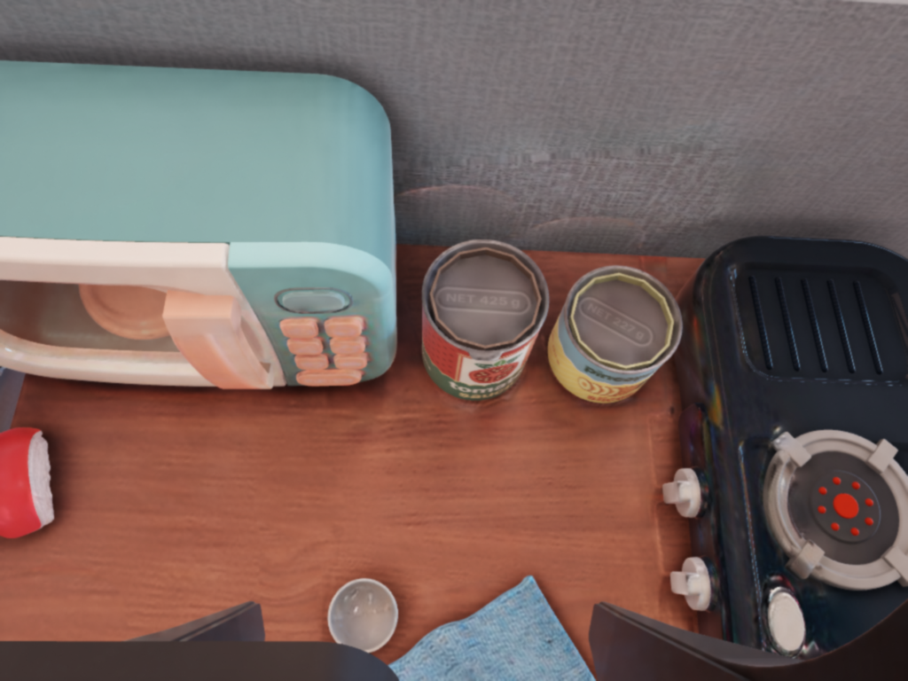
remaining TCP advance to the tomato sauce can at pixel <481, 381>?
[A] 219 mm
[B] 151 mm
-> A
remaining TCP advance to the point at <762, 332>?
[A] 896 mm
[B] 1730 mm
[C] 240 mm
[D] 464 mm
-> C
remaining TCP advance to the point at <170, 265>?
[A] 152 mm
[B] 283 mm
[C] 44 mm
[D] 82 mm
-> A
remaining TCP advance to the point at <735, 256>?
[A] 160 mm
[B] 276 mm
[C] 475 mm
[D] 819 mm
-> B
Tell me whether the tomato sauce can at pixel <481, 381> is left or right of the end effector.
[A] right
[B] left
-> A
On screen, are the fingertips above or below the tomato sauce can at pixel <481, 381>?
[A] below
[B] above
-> A
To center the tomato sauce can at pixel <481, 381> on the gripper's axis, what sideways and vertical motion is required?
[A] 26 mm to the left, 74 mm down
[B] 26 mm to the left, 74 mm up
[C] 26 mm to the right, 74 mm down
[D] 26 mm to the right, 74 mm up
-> C
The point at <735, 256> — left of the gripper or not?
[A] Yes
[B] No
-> B
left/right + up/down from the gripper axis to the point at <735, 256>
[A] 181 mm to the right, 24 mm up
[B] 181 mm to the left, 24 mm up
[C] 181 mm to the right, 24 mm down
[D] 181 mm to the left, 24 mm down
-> C
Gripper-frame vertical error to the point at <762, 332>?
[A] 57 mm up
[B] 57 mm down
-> B
